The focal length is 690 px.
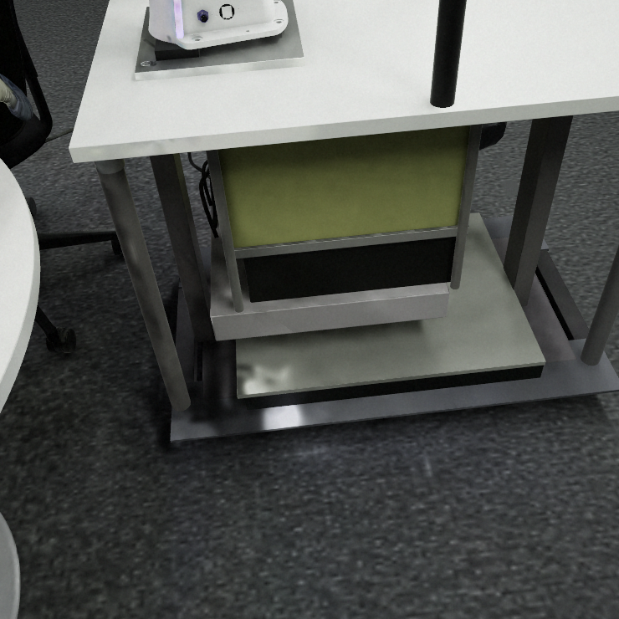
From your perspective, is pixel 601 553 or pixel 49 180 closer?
pixel 601 553

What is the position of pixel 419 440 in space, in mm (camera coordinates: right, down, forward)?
(234, 278, 1461)

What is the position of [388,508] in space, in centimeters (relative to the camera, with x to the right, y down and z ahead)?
(15.6, 39.1, 135.2)

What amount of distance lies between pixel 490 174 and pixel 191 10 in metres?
1.345

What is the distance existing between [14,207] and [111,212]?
216mm

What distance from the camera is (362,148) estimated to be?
1.106 m

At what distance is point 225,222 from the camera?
1.164 m

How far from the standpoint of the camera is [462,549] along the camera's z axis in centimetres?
128.7

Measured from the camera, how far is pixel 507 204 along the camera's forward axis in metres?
2.036

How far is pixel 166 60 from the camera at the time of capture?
1053 mm

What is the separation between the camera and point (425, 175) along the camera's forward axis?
1.154 metres

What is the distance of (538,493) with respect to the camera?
1.363 meters

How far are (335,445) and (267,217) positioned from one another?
0.542 m

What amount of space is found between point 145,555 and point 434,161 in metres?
0.895

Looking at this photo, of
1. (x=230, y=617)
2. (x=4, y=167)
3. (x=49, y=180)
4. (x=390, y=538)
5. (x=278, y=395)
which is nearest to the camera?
(x=4, y=167)

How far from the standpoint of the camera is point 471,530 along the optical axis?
4.304ft

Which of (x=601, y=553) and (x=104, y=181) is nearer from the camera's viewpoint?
(x=104, y=181)
